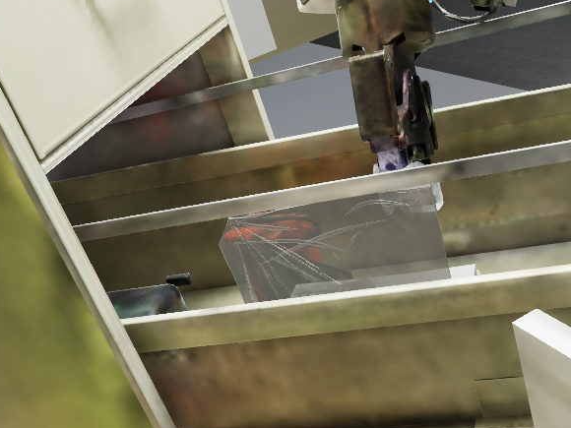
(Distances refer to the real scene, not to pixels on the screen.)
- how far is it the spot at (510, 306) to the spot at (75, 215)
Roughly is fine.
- The actual distance between the spot at (510, 306) and the spot at (75, 215) is close to 63 centimeters.
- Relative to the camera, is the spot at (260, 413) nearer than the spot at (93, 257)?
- yes
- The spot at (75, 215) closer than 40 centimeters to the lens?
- no
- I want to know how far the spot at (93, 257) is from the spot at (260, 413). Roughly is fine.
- The spot at (93, 257) and the spot at (260, 413) are 46 centimeters apart.
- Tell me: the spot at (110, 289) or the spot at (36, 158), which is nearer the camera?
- In the depth comparison of the spot at (110, 289) and the spot at (36, 158), the closer one is the spot at (36, 158).
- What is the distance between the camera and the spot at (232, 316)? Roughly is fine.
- The spot at (232, 316) has a depth from the camera of 55 centimeters.
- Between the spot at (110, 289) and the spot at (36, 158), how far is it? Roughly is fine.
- In the real scene, the spot at (36, 158) and the spot at (110, 289) are separated by 52 centimeters, point to point.
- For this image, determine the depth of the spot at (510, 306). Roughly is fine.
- Judging by eye, the spot at (510, 306) is 48 centimeters from the camera.
